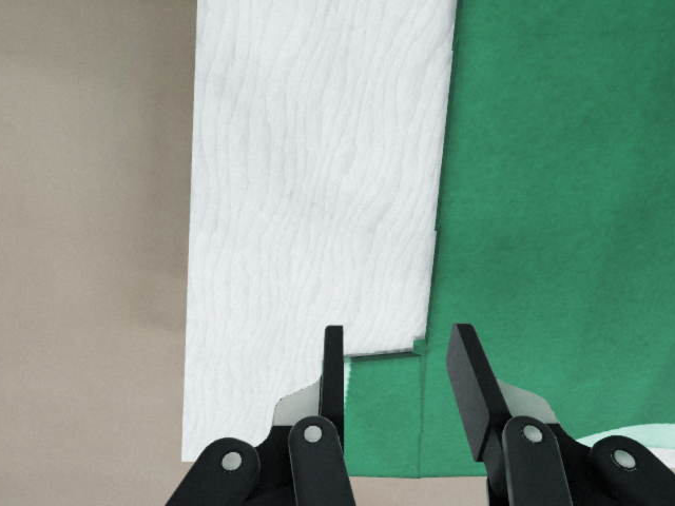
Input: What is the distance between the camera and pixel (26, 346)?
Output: I'd say 11.5 in.
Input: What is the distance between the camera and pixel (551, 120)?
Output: I'd say 5.9 in.
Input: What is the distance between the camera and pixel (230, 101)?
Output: I'd say 5.5 in.
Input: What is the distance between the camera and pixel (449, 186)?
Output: I'd say 6.3 in.
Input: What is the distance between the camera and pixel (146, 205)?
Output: I'd say 9.8 in.
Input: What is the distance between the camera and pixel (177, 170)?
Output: I'd say 9.4 in.
